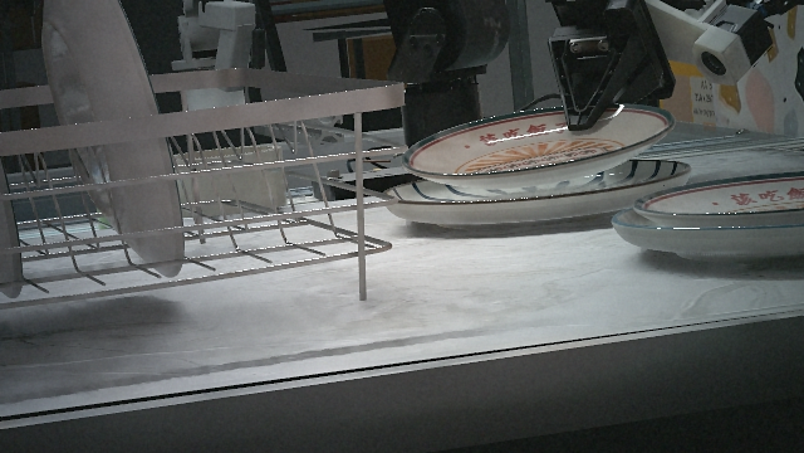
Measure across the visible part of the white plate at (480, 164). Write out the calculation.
Real size: about 17.7 cm
Edges: (403, 167), (674, 126)
Size in pixels = sqrt((674 - 403)^2 + (167 - 126)^2) = 274 px
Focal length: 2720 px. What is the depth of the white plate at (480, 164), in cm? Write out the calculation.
Distance from the camera = focal length * real size / size in pixels = 2720 * 17.7 / 274 = 175.7 cm
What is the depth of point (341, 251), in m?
1.692
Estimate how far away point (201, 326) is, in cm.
141.8
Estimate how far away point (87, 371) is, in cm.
131.2
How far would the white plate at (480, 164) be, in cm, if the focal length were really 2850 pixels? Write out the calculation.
Distance from the camera = focal length * real size / size in pixels = 2850 * 17.7 / 274 = 184.1 cm
